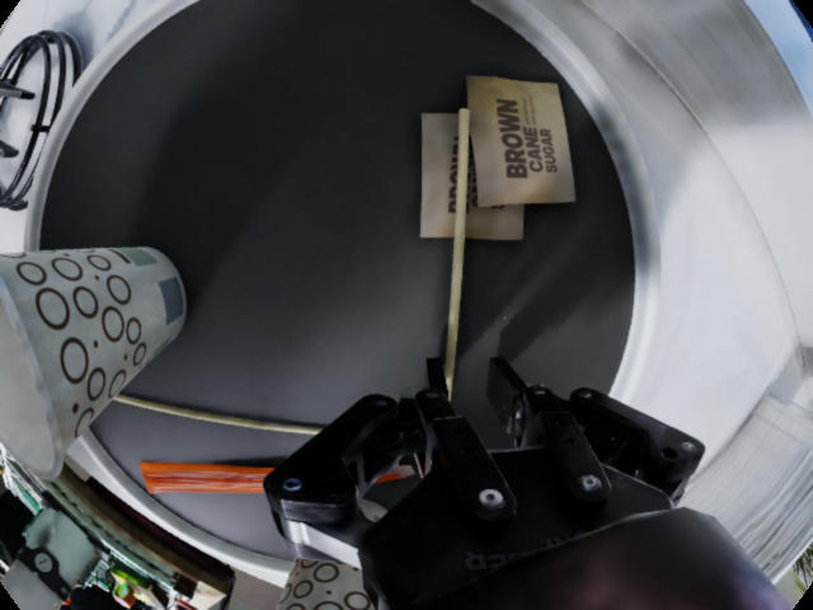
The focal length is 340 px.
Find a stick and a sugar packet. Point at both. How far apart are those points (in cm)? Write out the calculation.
Stick: pixel (465, 136), depth ≈ 13.8 cm
Sugar packet: pixel (433, 173), depth ≈ 14.9 cm
Gap across the image ≈ 2.0 cm
Depth gap = 14.9 − 13.8 = 1.1 cm
Distance = √(gap across the image² + depth gap²) = √(2.0² + 1.1²) = 2.3 cm
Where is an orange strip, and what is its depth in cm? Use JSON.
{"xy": [155, 477], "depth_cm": 18.9}
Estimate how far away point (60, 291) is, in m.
0.072
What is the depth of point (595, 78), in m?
0.130
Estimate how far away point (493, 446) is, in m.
0.196
